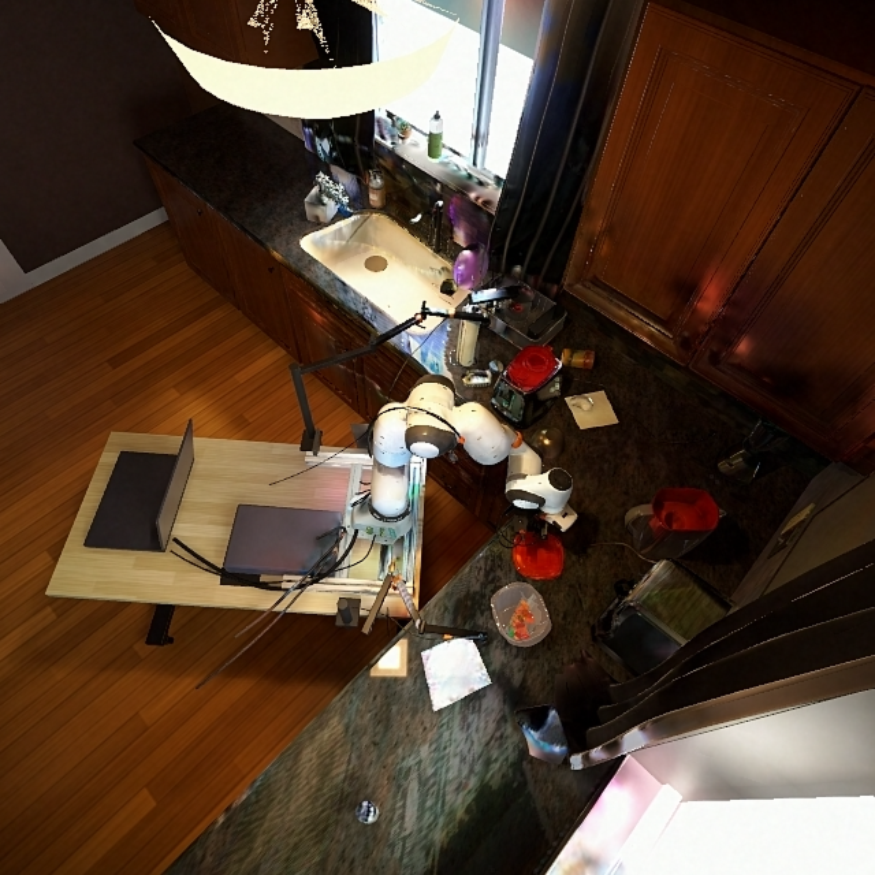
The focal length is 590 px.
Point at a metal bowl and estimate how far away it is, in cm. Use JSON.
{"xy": [555, 440], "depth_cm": 202.4}
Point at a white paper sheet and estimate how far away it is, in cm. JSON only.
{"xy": [446, 665], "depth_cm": 166.5}
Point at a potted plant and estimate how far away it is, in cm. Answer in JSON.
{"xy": [323, 208], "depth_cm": 259.0}
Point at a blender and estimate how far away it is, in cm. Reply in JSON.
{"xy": [741, 466], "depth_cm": 198.0}
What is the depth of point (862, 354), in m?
1.275
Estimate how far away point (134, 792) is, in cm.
224.2
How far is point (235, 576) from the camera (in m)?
1.882
